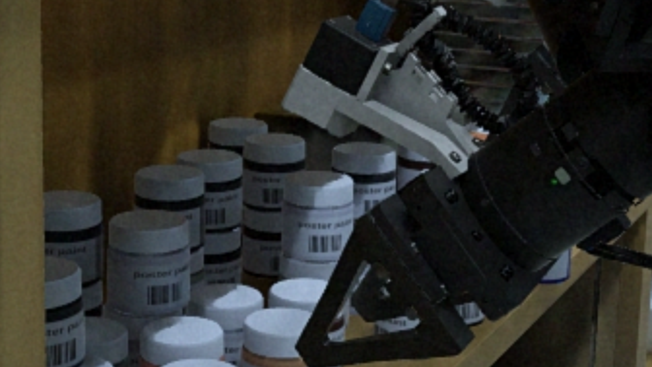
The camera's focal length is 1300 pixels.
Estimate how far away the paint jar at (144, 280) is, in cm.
76.1
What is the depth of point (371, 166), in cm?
93.7
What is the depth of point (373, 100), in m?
0.58
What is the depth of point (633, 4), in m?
0.47
